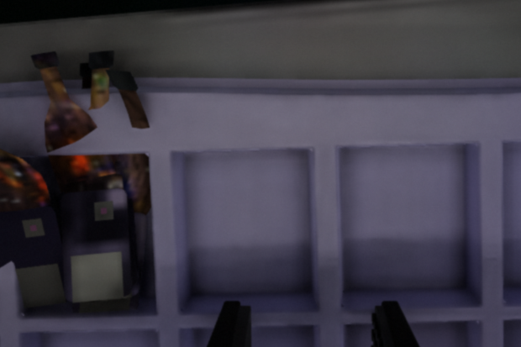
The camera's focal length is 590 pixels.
**Question:** In the wrist view, how should the gripper be shifted to sit in line with the brown electronic component at [67, 115] (centimeters)? Roughly is fine. Use signs: + is right and down.
**Answer:** [-8, -6]

**Question:** Would the gripper still be short of the brown electronic component at [67, 115] after advancing 2 centimetres in the direction it points?
**Answer:** yes

